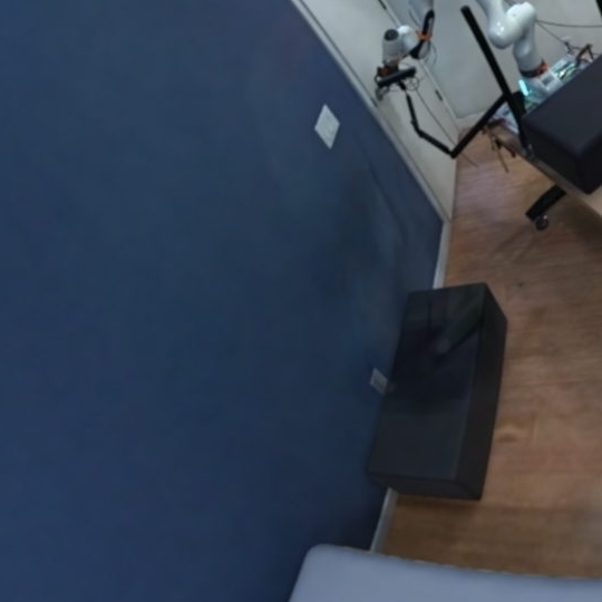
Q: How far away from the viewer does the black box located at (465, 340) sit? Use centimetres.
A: 208 cm
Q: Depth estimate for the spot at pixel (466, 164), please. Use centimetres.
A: 316 cm
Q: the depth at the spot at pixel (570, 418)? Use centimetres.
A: 195 cm
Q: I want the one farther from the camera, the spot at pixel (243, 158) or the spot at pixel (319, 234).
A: the spot at pixel (319, 234)
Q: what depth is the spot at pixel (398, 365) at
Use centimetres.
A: 222 cm
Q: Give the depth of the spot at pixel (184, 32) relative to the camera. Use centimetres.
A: 146 cm
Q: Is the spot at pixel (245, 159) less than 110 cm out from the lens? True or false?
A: false
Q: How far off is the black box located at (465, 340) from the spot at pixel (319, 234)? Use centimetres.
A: 76 cm
